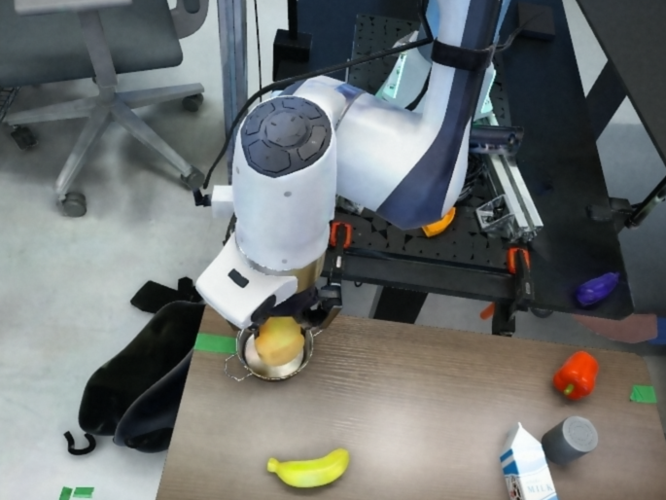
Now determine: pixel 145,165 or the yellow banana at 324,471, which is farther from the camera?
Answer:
pixel 145,165
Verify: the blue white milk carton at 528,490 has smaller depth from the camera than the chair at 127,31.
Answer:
Yes.
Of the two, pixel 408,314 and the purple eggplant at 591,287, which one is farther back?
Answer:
pixel 408,314
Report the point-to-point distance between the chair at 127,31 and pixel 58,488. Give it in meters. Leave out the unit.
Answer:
1.145
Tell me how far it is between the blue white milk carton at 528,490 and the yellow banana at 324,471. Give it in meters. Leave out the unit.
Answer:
0.234
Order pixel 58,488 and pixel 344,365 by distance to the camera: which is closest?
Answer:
pixel 344,365
